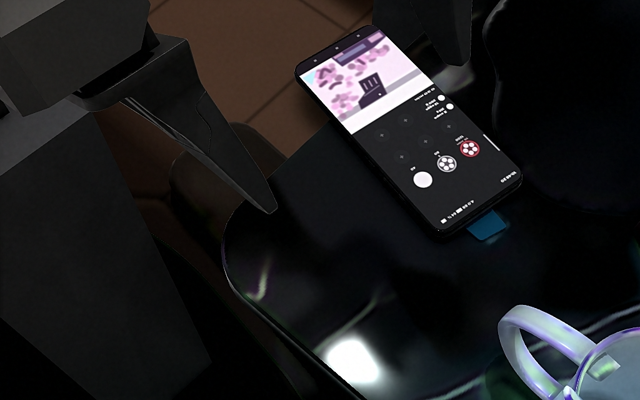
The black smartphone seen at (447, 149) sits 484 mm from the camera.
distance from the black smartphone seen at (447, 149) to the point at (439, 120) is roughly 23 mm
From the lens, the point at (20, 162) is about 498 mm away.
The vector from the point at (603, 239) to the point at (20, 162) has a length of 381 mm.
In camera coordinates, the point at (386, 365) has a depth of 430 mm.
